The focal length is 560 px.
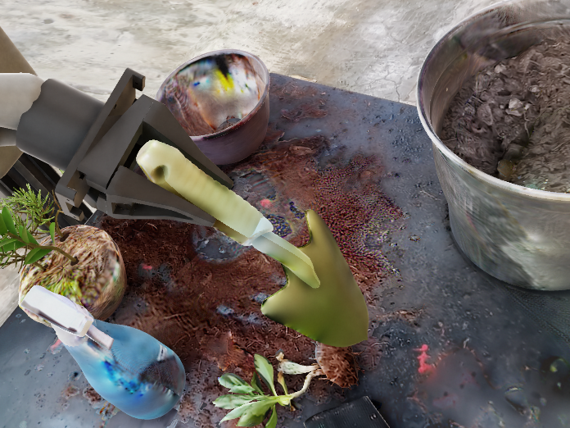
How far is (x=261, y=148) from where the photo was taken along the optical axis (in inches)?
33.12

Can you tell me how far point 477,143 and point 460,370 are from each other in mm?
238

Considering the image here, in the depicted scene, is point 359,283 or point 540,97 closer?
point 540,97

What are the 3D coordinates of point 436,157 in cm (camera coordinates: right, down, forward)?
(15.0, -5.6, 56.4)

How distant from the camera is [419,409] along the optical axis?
1.934 feet

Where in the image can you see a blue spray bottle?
(157, 374)

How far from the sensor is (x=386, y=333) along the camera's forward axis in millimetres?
641

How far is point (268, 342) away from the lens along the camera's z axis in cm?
66.5

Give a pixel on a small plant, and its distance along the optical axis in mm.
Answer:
[342, 373], 588 mm

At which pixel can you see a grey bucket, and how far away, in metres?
(494, 89), 0.609 metres

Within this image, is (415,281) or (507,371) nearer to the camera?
(507,371)

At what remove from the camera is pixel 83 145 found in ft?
1.163

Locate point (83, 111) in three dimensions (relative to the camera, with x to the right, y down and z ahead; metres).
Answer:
(-0.135, -0.069, 0.365)

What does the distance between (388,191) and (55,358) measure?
493 millimetres

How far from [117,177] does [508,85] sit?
1.457 ft

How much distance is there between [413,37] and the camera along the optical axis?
78.51 inches

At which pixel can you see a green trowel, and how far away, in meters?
(321, 282), 0.494 meters

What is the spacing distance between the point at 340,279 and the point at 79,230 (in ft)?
1.273

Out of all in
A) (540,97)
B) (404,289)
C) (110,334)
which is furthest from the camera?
(404,289)

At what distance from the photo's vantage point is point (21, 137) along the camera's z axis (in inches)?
14.29

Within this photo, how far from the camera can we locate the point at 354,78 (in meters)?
1.936
